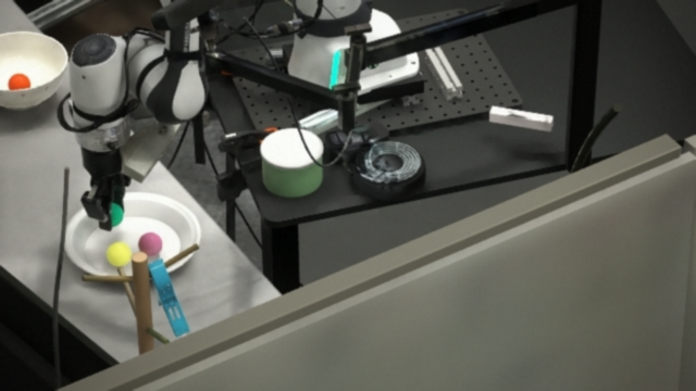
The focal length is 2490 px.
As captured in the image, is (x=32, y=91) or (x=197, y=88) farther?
(x=32, y=91)

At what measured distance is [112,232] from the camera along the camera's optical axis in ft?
13.513

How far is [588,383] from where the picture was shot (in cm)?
299.2

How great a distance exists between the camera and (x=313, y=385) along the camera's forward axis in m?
2.714

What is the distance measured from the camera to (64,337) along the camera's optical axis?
3151 millimetres

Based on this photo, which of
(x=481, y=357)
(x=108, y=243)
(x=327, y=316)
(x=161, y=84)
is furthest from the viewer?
(x=108, y=243)

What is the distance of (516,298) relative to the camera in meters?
2.824

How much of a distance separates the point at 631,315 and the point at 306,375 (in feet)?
1.534

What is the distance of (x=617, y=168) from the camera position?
9.280 feet

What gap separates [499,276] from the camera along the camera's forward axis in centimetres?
278.7

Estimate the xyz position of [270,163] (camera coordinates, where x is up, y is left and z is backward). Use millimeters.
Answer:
(52, 127, -4073)

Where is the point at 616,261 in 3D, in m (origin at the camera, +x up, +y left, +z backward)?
(-0.076, -0.310, -2.889)

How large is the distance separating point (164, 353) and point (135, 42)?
136.9 cm

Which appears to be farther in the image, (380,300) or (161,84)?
(161,84)

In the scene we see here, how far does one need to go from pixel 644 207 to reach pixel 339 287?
403 mm

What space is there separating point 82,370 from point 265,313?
22.36 inches

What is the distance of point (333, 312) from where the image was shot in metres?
2.670

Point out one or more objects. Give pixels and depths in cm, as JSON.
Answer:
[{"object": "yellow ball", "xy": [116, 249], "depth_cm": 402.7}, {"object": "blue clothes peg", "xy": [168, 295], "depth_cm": 358.6}, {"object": "green container", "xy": [295, 178], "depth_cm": 408.0}]
